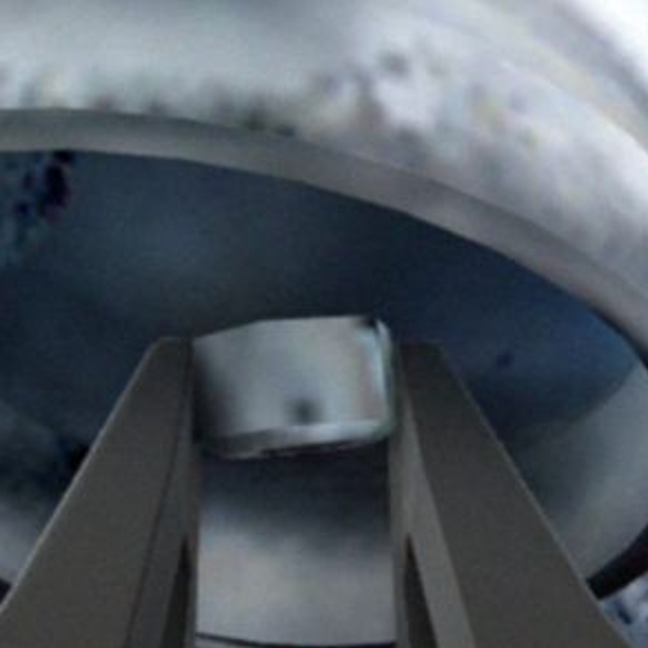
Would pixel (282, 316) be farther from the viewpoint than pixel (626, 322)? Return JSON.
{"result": true}
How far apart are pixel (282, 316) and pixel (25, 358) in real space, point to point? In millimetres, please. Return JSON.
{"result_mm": 31}
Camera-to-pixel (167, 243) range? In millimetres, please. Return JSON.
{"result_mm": 143}
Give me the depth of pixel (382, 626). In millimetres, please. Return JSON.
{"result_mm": 108}
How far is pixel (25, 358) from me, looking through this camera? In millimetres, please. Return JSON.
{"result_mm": 127}
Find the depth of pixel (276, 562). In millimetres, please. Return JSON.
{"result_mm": 116}
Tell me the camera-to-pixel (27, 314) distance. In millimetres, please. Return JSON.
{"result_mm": 129}
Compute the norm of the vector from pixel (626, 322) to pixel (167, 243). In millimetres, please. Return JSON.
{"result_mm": 86}
